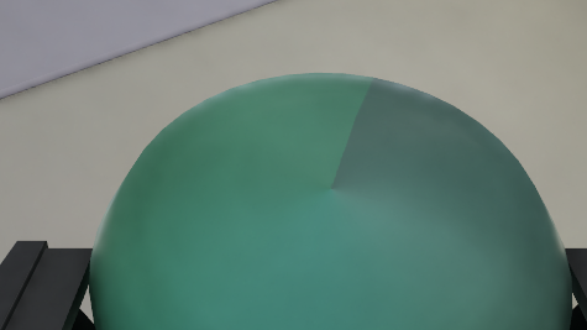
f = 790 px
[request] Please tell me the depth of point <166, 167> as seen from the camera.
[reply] 116 mm
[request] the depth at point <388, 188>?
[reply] 108 mm
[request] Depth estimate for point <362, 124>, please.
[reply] 117 mm
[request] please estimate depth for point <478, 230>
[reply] 106 mm
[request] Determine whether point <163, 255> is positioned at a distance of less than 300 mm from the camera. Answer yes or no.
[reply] yes
